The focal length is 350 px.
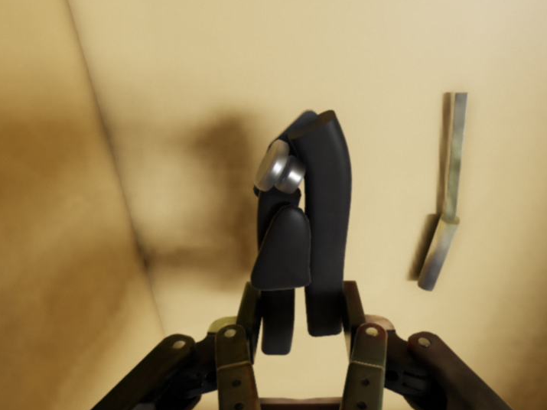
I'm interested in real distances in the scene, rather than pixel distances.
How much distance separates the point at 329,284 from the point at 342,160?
0.210 feet

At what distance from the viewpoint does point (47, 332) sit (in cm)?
16.1

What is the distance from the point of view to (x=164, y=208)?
22.6cm

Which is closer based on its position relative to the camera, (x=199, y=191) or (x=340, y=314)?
(x=340, y=314)

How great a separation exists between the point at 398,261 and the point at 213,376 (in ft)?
0.48

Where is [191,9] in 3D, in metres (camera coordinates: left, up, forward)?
(0.038, 0.091, 0.167)

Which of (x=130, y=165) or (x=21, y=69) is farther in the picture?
(x=130, y=165)

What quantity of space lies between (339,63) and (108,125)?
0.13 m

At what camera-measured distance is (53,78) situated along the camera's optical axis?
16.2cm

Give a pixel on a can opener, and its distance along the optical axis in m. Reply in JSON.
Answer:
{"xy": [282, 253], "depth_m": 0.141}

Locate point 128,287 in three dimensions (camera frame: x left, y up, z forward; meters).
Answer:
(0.091, -0.052, 0.230)

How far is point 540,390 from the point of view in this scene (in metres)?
0.29

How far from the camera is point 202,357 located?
0.448ft

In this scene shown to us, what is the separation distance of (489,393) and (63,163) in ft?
0.63

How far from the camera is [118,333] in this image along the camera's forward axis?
8.65 inches

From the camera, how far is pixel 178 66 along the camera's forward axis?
181mm

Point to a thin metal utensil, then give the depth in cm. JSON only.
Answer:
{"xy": [432, 267], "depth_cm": 21.6}

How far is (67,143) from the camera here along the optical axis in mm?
172

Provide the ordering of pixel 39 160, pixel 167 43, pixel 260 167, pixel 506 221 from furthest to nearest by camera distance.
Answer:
pixel 506 221 > pixel 167 43 > pixel 39 160 > pixel 260 167
